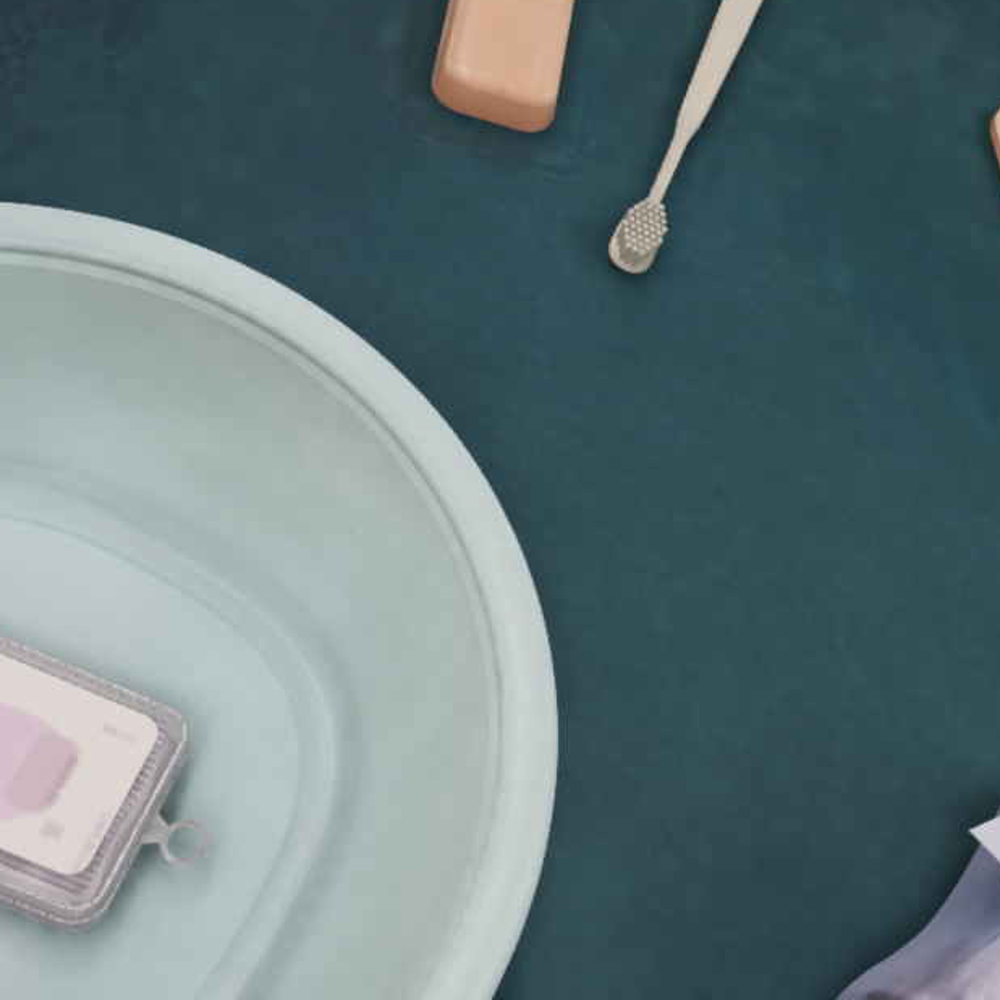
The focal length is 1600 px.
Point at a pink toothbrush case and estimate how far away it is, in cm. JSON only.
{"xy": [500, 63], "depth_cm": 56.2}
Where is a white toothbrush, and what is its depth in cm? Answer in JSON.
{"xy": [733, 15], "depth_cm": 62.3}
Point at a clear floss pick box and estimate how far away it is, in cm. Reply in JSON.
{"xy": [25, 753], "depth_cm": 39.6}
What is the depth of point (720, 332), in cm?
56.4
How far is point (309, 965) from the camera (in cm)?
40.5
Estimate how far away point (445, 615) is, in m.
0.41
